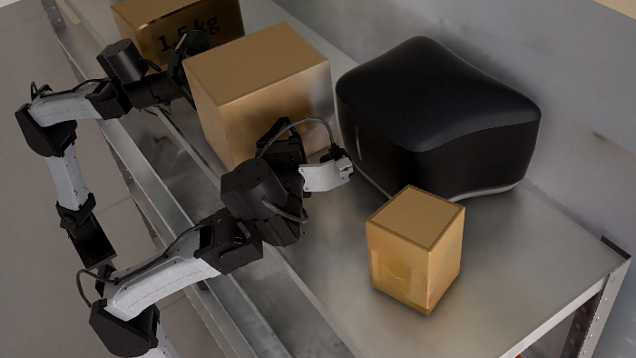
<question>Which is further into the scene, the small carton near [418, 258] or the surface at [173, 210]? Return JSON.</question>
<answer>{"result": "surface at [173, 210]"}</answer>
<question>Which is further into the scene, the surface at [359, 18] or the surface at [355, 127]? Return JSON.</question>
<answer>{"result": "surface at [359, 18]"}</answer>
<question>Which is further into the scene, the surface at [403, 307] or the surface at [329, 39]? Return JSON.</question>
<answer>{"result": "surface at [329, 39]"}</answer>
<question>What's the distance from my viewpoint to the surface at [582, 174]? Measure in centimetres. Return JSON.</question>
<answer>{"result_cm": 87.2}</answer>
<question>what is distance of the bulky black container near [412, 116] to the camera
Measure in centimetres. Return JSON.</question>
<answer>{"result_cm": 84.1}</answer>
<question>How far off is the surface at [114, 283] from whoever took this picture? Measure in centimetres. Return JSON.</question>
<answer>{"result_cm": 89.7}</answer>
